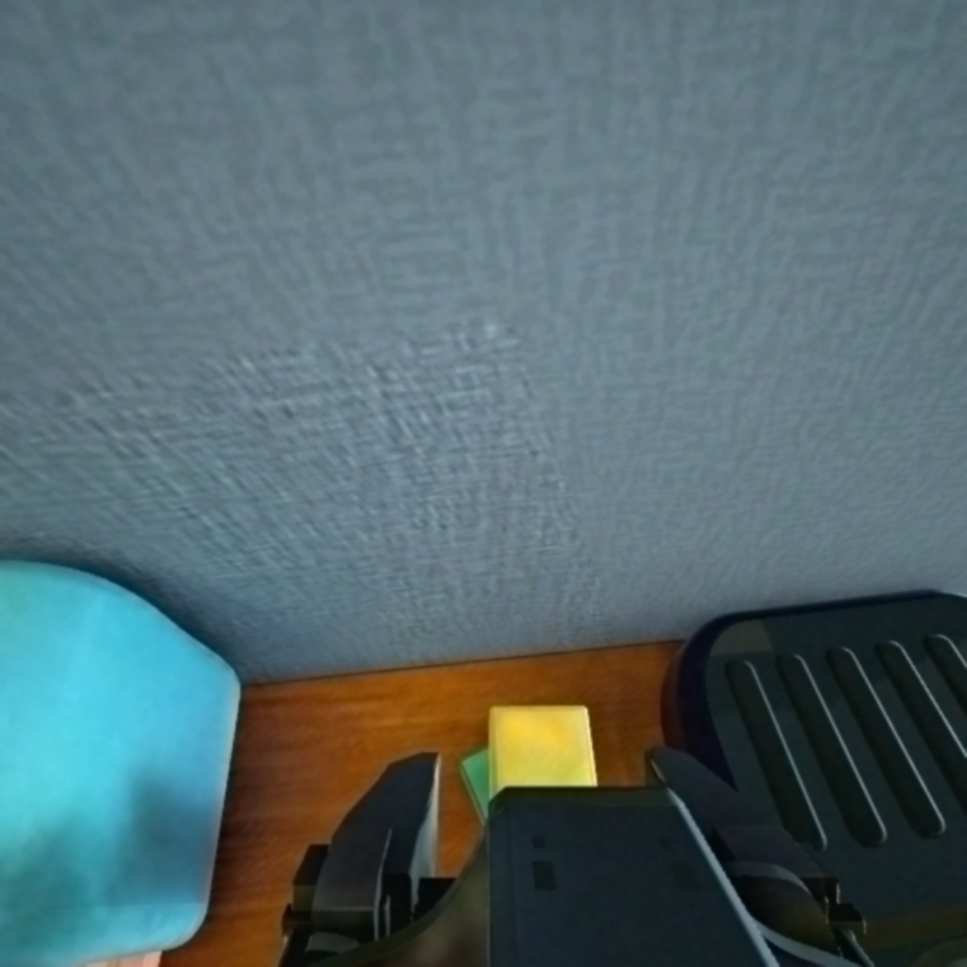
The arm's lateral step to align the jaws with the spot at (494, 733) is 1.1 centimetres left.
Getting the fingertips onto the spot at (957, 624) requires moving 20.6 centimetres right, 0.8 centimetres up and 11.3 centimetres forward.
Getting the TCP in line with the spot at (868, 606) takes 16.8 centimetres right and 1.5 centimetres up.
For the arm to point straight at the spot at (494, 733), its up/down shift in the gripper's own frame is 0.6 centimetres up.
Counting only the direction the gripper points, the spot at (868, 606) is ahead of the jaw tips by 11.9 centimetres.
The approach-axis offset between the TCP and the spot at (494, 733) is 1.5 centimetres.
